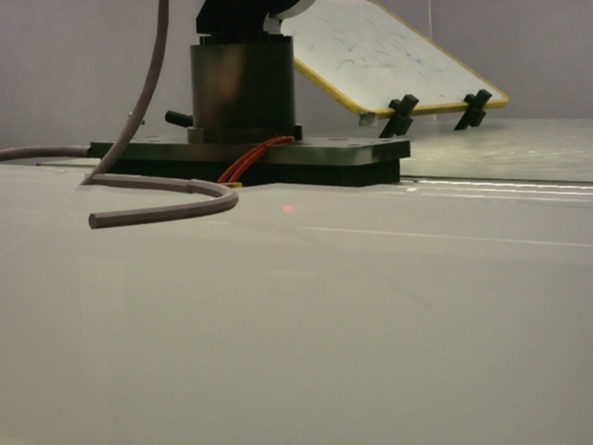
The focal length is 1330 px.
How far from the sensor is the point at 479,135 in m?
1.243

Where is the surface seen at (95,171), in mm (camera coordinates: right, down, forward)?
(-113, -28, 750)

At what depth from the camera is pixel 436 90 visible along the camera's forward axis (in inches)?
51.60

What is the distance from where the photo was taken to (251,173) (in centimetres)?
77.2

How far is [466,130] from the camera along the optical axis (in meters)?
1.340

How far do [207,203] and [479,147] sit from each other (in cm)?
52.8

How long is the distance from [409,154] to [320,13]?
602 mm

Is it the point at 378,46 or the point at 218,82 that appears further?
the point at 378,46

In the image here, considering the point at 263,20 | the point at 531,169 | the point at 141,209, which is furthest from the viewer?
the point at 531,169

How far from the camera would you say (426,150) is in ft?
3.484

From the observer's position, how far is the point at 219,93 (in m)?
0.778

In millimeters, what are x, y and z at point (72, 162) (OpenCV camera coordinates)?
(-170, -46, 1017)

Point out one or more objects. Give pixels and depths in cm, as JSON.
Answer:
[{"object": "cable", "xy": [199, 186], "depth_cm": 67.7}]

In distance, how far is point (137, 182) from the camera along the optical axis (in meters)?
0.726

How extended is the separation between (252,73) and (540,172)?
196 mm

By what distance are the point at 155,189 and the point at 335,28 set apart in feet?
2.122

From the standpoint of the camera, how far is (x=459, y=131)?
1315 mm

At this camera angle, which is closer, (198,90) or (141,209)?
(141,209)
